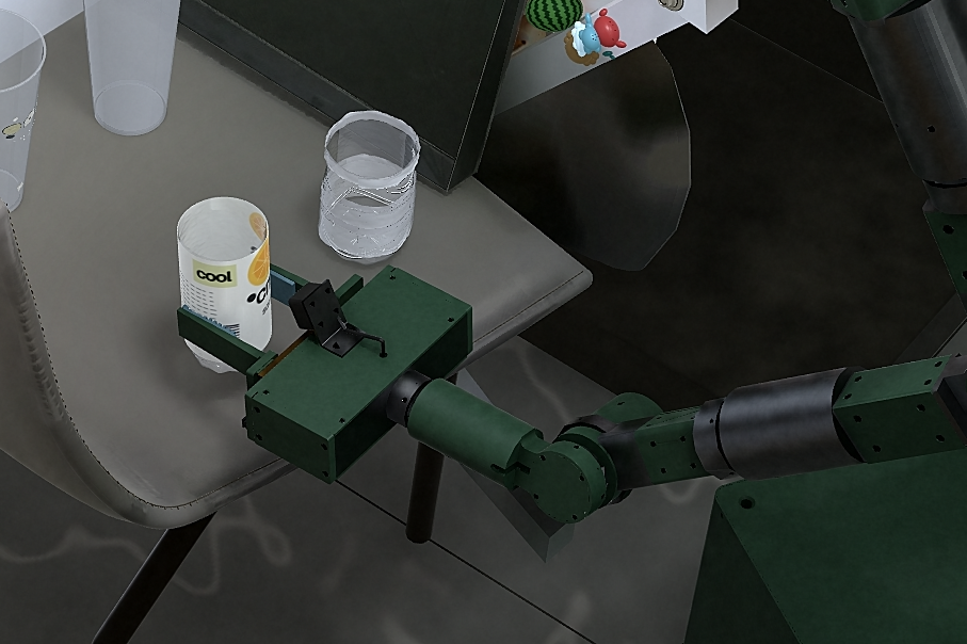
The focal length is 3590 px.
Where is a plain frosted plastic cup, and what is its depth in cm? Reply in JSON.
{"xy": [129, 17], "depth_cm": 251.8}
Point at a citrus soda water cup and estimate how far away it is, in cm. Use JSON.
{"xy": [239, 268], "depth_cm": 235.9}
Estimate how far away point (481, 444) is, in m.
2.301
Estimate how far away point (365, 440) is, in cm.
233.8
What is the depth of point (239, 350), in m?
2.374
